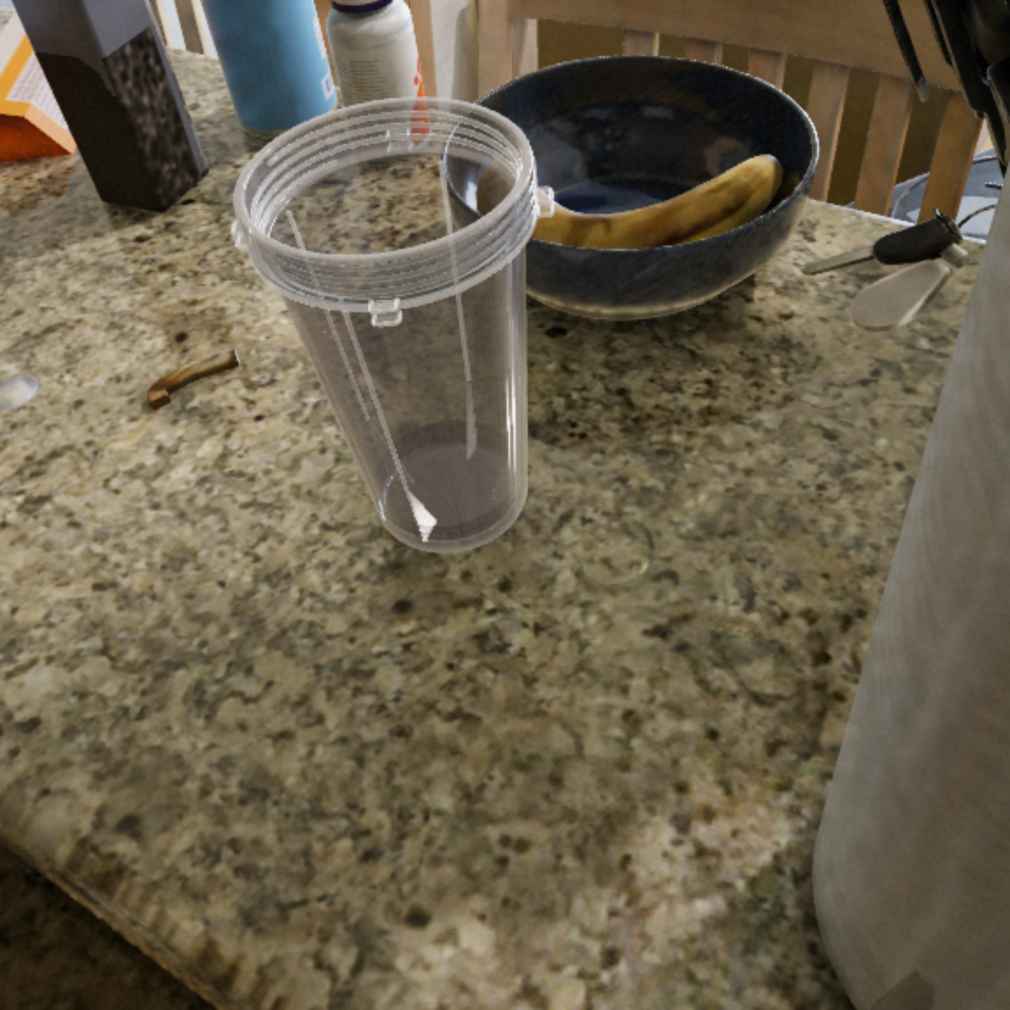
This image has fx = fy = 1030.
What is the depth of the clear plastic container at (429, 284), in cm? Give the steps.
Real size ≈ 15.1 cm
Opposite edges: (337, 110), (527, 468)
Size in the image = √((527 - 337)² + (468 - 110)²) = 405 px
Depth = focal length · real size / size in the image = 1030 · 15.1 / 405 = 38.4 cm
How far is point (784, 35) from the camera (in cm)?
66.7
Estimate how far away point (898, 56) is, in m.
0.633
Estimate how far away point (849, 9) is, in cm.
63.9
